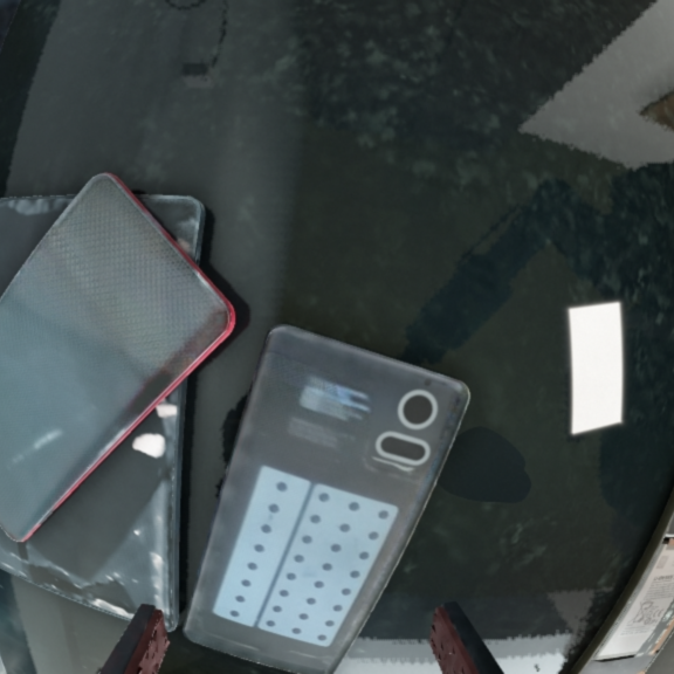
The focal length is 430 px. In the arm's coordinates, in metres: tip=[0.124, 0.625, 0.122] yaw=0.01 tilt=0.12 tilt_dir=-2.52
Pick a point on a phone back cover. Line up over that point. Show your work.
Phone back cover: at (392, 428)
Where the gripper would land: (308, 561)
Offset right in the image: about 0.031 m
Offset up in the image: about 0.059 m
Image right, in the arm's axes = (cos(yaw), sin(yaw)) = (cos(0.01), sin(0.01)) = (1.000, 0.010)
Image up, in the arm's axes = (-sin(yaw), cos(yaw)) = (-0.010, 1.000)
Move = offset right * image right + offset up * image up = 0.031 * (1.000, 0.010) + 0.059 * (-0.010, 1.000) = (0.030, 0.059) m
Goal = tip + move = (0.124, 0.625) + (0.030, 0.059) = (0.154, 0.684) m
Length of the move = sqrt(0.030^2 + 0.059^2) = 0.066 m
Lined up before the move (within 0.02 m)? 0.066 >= 0.02, so no
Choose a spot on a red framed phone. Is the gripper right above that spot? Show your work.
Red framed phone: at (59, 334)
Where the gripper would land: (308, 561)
Offset right in the image: about -0.091 m
Offset up in the image: about 0.094 m
Image right, in the arm's axes = (cos(yaw), sin(yaw)) = (cos(0.01), sin(0.01)) = (1.000, 0.010)
Image up, in the arm's axes = (-sin(yaw), cos(yaw)) = (-0.010, 1.000)
Move = offset right * image right + offset up * image up = -0.091 * (1.000, 0.010) + 0.094 * (-0.010, 1.000) = (-0.092, 0.093) m
Goal = tip + move = (0.124, 0.625) + (-0.092, 0.093) = (0.032, 0.718) m
Length of the move = sqrt((-0.092)^2 + 0.093^2) = 0.131 m
Lined up (within 0.02 m)? 0.131 >= 0.02, so no
